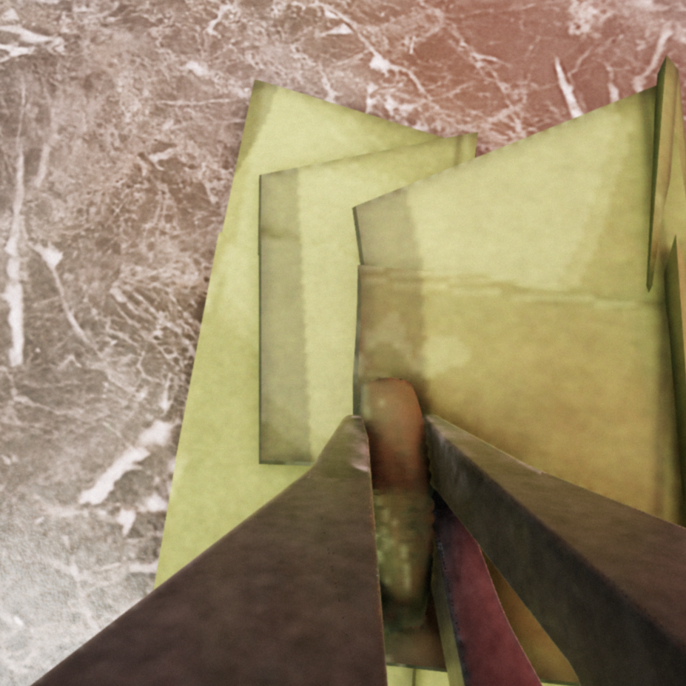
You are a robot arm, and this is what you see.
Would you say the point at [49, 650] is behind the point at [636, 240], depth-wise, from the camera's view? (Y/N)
Y

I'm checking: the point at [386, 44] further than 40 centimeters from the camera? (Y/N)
N

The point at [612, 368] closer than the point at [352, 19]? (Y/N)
Y

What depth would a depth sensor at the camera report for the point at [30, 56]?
21 centimeters

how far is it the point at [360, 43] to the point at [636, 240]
15 centimeters

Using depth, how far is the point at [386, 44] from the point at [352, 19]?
2 centimeters

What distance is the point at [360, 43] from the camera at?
21 centimeters

